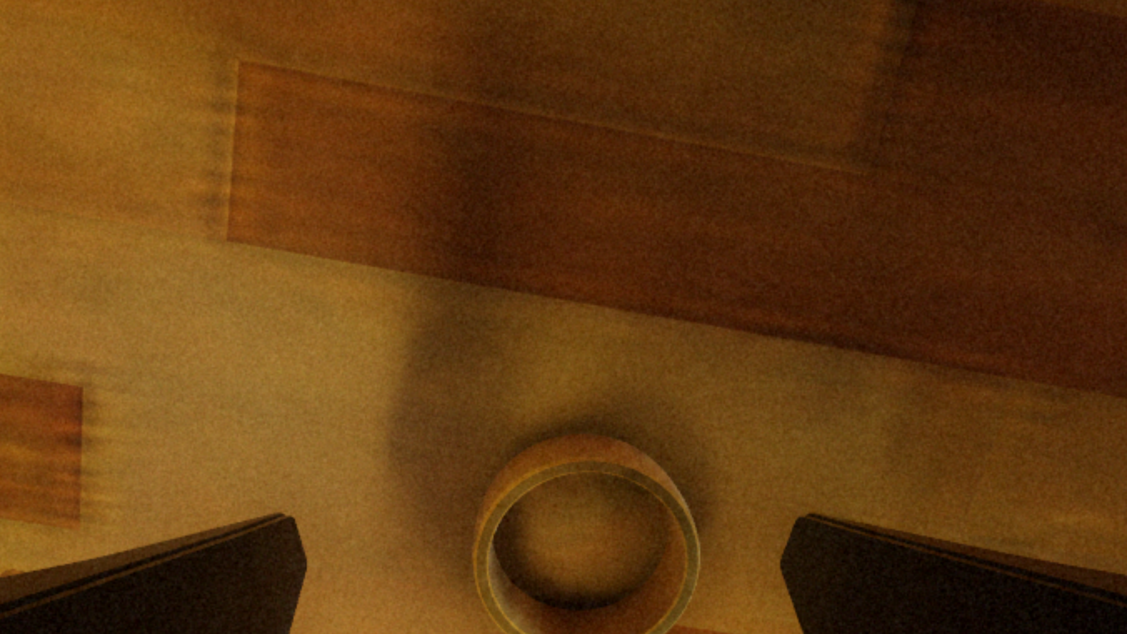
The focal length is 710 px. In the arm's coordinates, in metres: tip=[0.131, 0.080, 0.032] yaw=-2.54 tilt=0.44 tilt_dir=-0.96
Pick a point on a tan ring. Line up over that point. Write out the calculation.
Tan ring: at (522, 611)
Spot straight below the gripper: (538, 467)
Gap right in the picture ~ -0.004 m
Gap up in the picture ~ -0.025 m
Picture right, in the arm's axes = (cos(yaw), sin(yaw)) = (cos(-2.54), sin(-2.54)) = (-0.824, -0.566)
Picture up, in the arm's axes = (-sin(yaw), cos(yaw)) = (0.566, -0.824)
Move = gap right * picture right + gap up * picture up = -0.004 * (-0.824, -0.566) + (-0.025) * (0.566, -0.824) = (-0.011, 0.023) m
Target = tip + move = (0.131, 0.080) + (-0.011, 0.023) = (0.120, 0.103) m
Length of the move = sqrt((-0.011)**2 + 0.023**2) = 0.025 m
Lined up to begin with (within 0.02 m)? 0.025 >= 0.02, so no
